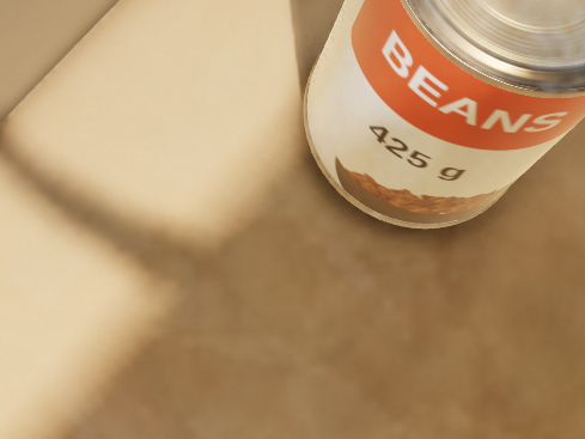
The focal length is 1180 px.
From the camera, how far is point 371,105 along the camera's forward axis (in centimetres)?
31.7

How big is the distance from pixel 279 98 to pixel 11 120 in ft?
0.276

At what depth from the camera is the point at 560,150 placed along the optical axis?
1.297ft

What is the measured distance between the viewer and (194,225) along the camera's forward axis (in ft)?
1.205

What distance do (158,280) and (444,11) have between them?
134mm

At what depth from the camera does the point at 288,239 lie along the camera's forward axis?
37.1cm

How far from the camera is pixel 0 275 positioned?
0.353 meters

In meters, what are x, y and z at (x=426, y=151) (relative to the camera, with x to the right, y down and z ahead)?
(0.036, -0.018, 0.316)

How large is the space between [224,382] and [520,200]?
0.380ft

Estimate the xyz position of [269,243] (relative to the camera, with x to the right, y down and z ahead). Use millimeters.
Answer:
(-7, 8, 370)

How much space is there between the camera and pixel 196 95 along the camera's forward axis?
37.9cm

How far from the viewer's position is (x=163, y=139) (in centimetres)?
37.3

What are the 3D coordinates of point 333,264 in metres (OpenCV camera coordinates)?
(0.013, 0.014, 0.371)

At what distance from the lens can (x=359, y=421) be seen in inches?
14.14

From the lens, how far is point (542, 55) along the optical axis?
0.898ft
